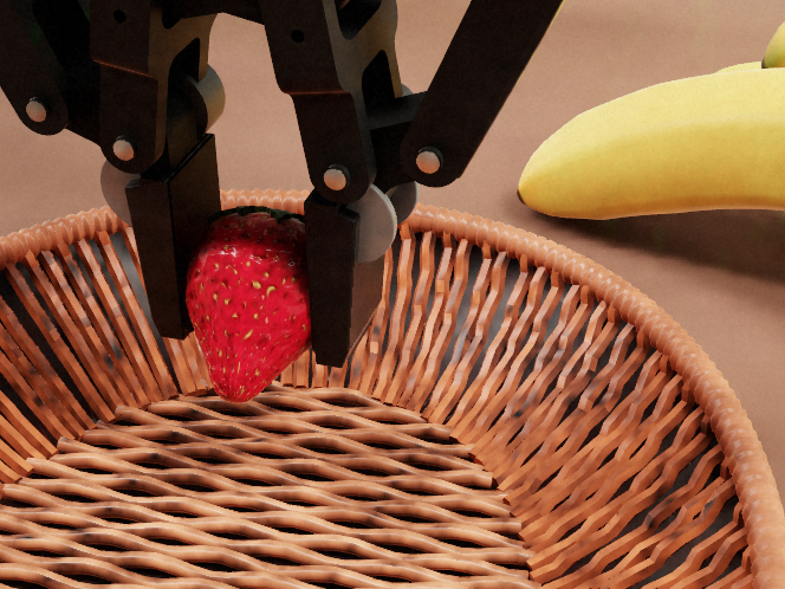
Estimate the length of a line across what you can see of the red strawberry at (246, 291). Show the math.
Actual size ≈ 3.9 cm
Edges: (242, 205), (253, 398)
Apparent size = √((253 - 242)² + (398 - 205)²) = 193 px
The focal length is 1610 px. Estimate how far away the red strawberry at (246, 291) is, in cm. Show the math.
Distance from the camera = focal length · actual size / apparent size = 1610 · 3.9 / 193 = 32.5 cm
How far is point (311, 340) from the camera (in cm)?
32.6
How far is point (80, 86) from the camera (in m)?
0.316
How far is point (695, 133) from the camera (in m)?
0.418
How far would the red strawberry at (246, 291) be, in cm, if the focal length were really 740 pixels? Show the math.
Distance from the camera = focal length · actual size / apparent size = 740 · 3.9 / 193 = 15.0 cm
